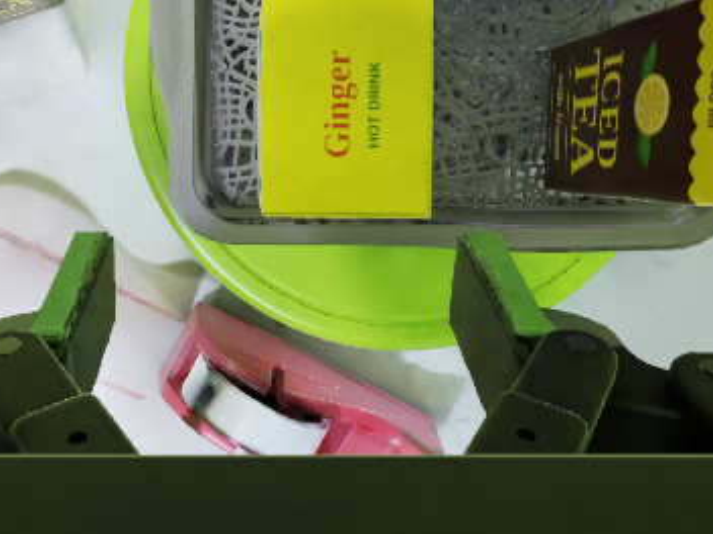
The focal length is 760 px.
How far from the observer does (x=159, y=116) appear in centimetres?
40.5

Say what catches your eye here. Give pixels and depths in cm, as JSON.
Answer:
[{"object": "small yellow box", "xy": [341, 146], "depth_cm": 21.7}]

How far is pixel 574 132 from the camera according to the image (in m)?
0.312

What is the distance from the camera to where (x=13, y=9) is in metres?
0.420

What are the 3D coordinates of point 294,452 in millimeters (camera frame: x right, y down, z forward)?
(-36, 101, 423)

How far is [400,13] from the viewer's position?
0.213 meters

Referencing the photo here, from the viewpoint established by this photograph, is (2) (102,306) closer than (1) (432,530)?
No

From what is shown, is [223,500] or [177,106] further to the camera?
[177,106]

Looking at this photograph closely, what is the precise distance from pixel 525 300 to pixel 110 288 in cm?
8.3

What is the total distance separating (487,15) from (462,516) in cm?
31.7

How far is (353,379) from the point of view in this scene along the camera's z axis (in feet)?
1.671

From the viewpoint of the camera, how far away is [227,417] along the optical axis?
410 millimetres

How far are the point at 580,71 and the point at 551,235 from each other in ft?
0.233

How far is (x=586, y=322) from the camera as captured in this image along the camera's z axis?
0.141m

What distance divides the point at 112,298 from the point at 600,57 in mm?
211

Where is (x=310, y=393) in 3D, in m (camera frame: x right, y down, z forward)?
(-0.028, 0.072, 0.444)

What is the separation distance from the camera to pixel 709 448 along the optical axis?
0.402 ft
